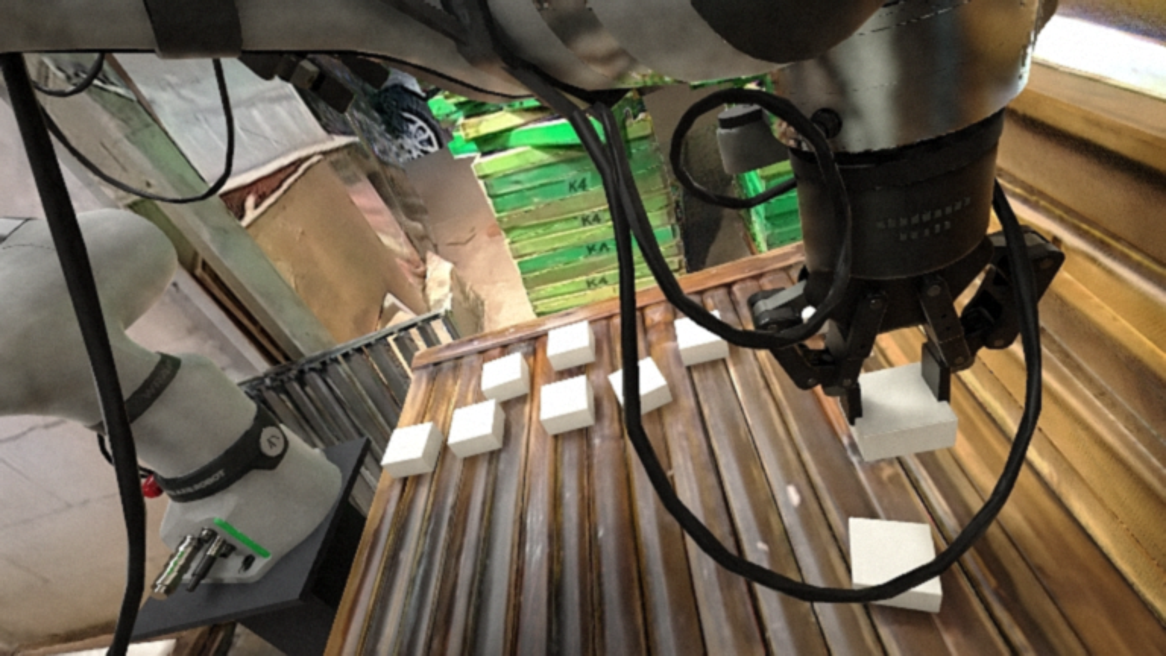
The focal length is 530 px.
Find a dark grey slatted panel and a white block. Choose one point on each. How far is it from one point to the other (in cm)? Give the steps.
Dark grey slatted panel: at (422, 322), depth ≈ 89.5 cm
White block: at (910, 418), depth ≈ 30.2 cm
Gap across the image ≈ 46.1 cm
Depth gap = 89.5 - 30.2 = 59.3 cm
Distance = √(gap across the image² + depth gap²) = √(46.1² + 59.3²) = 75.1 cm
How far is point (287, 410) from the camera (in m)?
0.95
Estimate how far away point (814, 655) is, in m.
0.33
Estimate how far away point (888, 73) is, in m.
0.17
